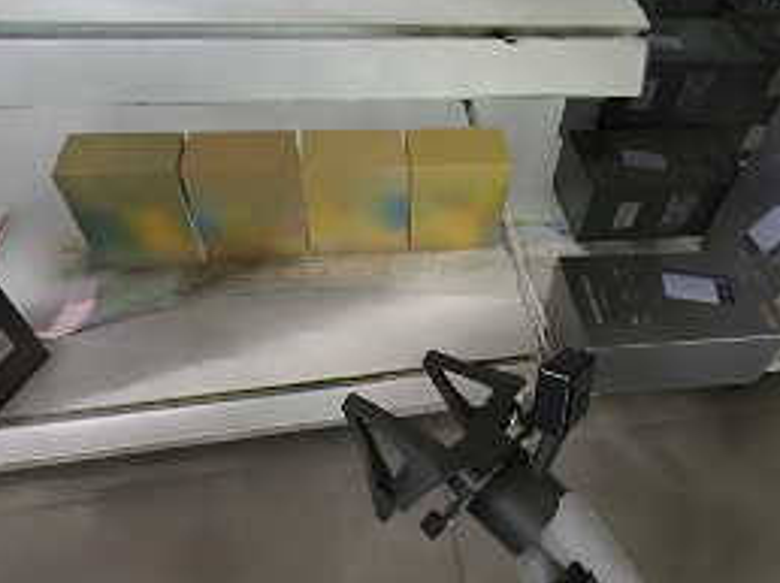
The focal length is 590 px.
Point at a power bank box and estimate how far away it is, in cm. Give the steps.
Position in the image: (633, 309)
Endpoints: (547, 328), (779, 312)
Apparent span = √((779 − 547)² + (328 − 312)²) = 233 px
Real span ≈ 19.5 cm
Distance from the camera = focal length × real span / apparent span = 590 × 19.5 / 233 = 49.4 cm
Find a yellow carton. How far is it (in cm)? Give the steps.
Position in the image: (113, 197)
Endpoints: (124, 132), (131, 265)
Apparent span = √((131 − 124)² + (265 − 132)²) = 133 px
Real span ≈ 11.9 cm
Distance from the camera = focal length × real span / apparent span = 590 × 11.9 / 133 = 52.8 cm
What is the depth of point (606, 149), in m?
0.625
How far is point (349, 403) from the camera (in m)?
0.381
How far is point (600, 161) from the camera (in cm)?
61.0
